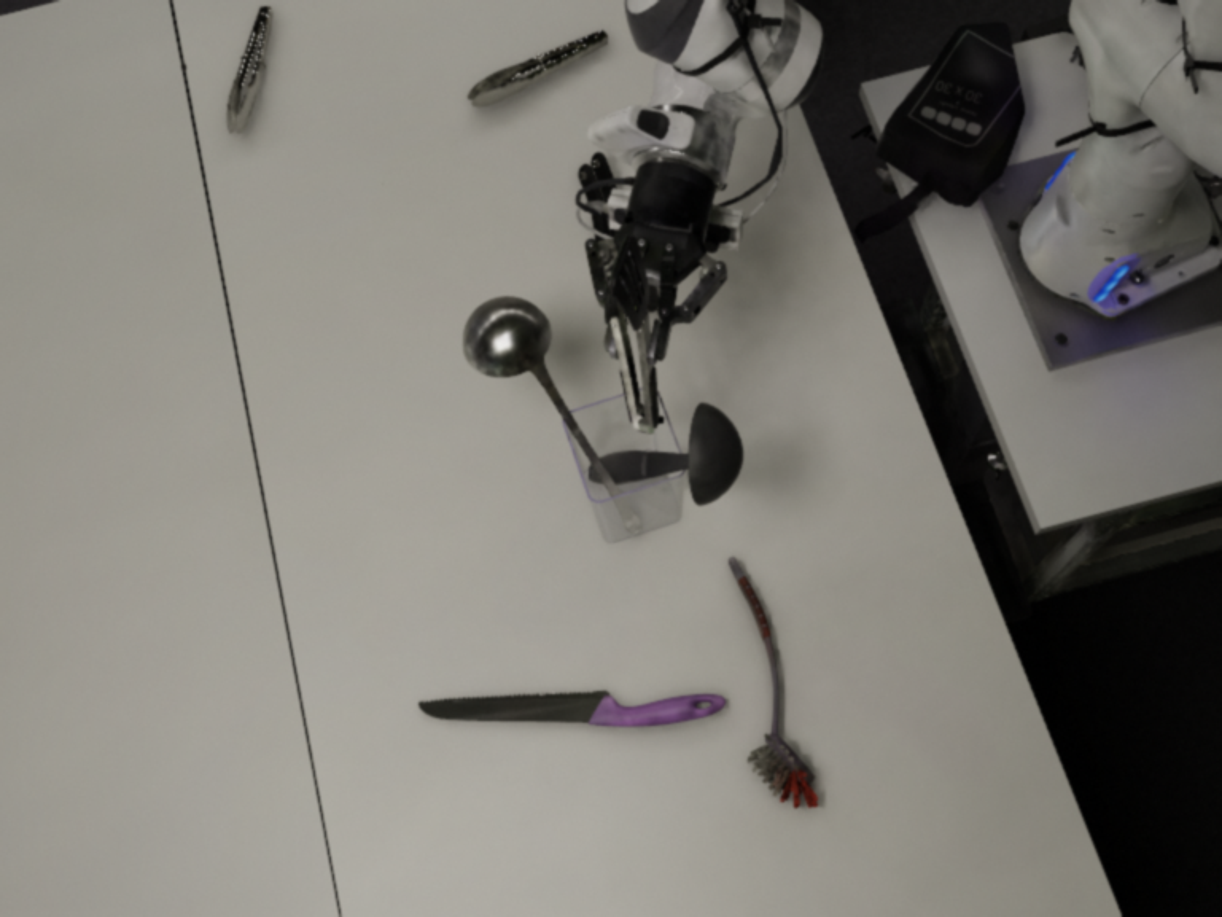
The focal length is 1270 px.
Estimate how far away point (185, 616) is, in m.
1.42
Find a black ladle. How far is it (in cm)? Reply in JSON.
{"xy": [708, 476], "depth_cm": 115.1}
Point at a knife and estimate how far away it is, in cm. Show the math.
Pixel: (607, 704)
Endpoints: (418, 703), (715, 712)
Span in pixels = √((715 - 418)² + (712 - 703)²) = 297 px
Physical span ≈ 31.7 cm
Distance from the camera = focal length × physical span / span in pixels = 1270 × 31.7 / 297 = 135.6 cm
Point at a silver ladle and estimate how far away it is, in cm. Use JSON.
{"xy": [500, 336], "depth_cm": 121.9}
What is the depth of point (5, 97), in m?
1.68
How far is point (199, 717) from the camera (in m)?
1.38
